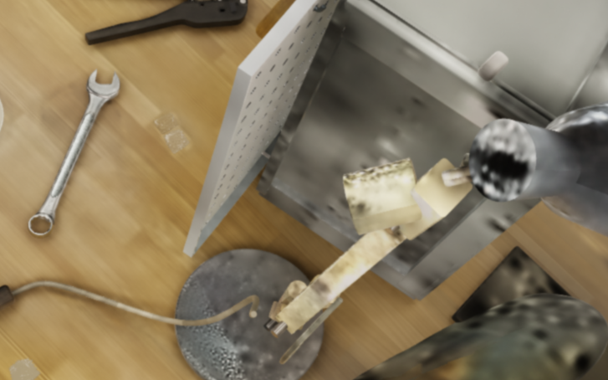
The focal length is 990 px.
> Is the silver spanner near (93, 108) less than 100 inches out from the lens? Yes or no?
Yes
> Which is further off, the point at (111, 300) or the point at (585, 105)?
The point at (111, 300)
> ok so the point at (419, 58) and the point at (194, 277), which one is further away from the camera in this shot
The point at (194, 277)
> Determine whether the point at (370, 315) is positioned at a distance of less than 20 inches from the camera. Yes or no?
No
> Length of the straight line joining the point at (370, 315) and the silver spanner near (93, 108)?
14.4 inches
